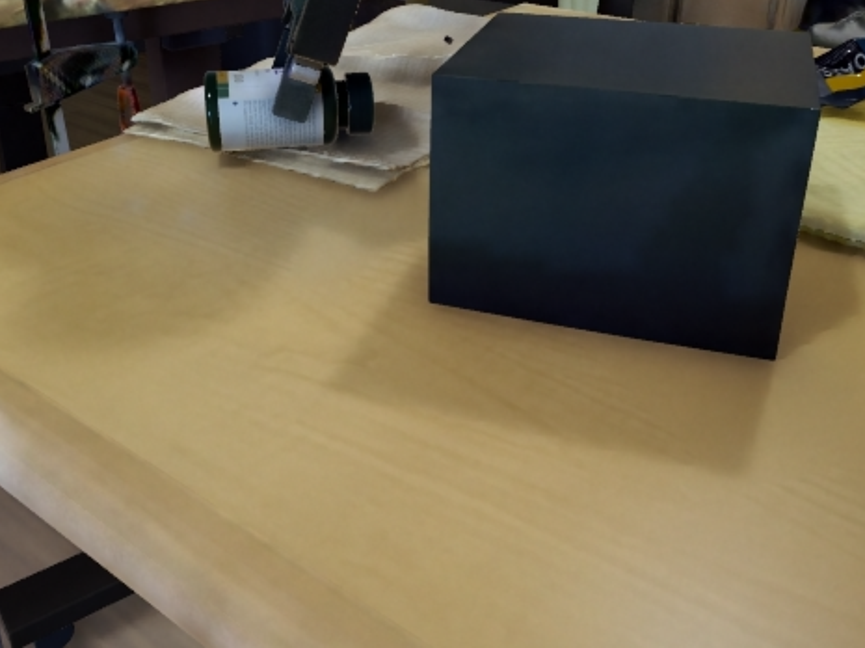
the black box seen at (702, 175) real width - 6 inches
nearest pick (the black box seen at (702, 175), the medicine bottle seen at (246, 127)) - the black box
